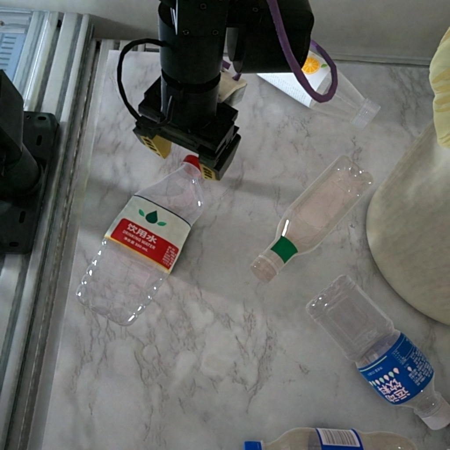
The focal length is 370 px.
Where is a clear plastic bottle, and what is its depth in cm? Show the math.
Location: (297, 223)
Endpoints: (296, 199), (331, 231)
Size in pixels = sqrt((331 - 296)**2 + (231 - 199)**2) = 47 px
Actual size ~ 5.5 cm
Distance from the camera = focal length * actual size / size in pixels = 370 * 5.5 / 47 = 43.3 cm
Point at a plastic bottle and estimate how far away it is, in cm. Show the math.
Location: (169, 213)
Endpoints: (103, 317), (187, 160)
Size in pixels = sqrt((187 - 103)**2 + (317 - 160)**2) = 178 px
Actual size ~ 21.2 cm
Distance from the camera = focal length * actual size / size in pixels = 370 * 21.2 / 178 = 44.1 cm
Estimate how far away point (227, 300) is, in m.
0.445
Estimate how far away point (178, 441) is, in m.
0.386
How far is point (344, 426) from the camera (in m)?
0.401
